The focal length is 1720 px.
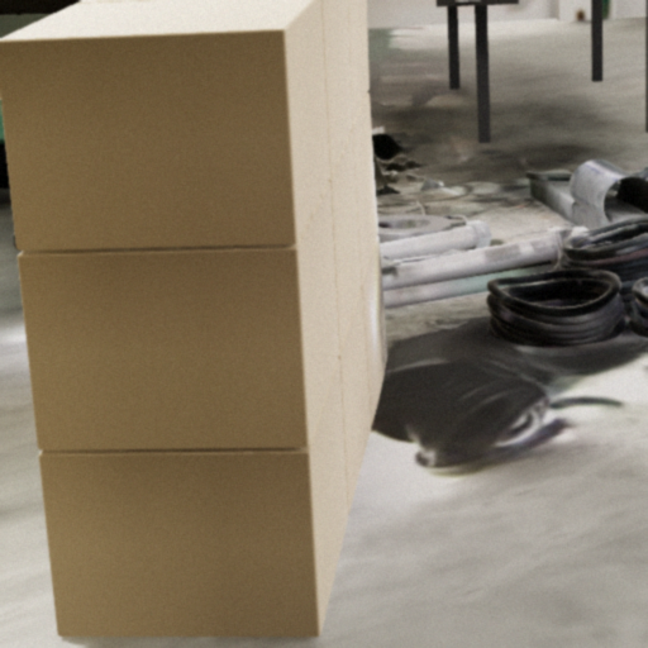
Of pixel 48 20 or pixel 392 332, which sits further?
pixel 392 332

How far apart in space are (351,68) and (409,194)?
2.190 m

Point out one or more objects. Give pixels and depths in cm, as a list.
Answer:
- short grey half pipe (585, 185): 472.2 cm

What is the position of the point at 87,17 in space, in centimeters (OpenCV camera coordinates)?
(-35.0, -45.5, 255.2)

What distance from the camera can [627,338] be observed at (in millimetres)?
3777

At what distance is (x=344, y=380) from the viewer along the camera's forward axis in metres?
2.945

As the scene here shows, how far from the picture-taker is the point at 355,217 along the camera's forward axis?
321.2 centimetres

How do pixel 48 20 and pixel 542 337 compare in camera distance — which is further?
pixel 542 337

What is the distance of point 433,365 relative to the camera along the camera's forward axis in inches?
146.08

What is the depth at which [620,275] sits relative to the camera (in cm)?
398.9

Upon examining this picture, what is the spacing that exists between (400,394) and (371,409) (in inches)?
6.95

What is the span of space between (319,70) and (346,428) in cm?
64.1

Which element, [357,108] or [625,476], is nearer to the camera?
[625,476]

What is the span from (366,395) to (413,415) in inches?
6.45

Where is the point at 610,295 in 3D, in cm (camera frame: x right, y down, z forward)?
(63.0, -6.3, 378.0)

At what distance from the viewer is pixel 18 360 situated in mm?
3920

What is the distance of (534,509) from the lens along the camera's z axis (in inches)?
117.21

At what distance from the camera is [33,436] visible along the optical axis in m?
3.434
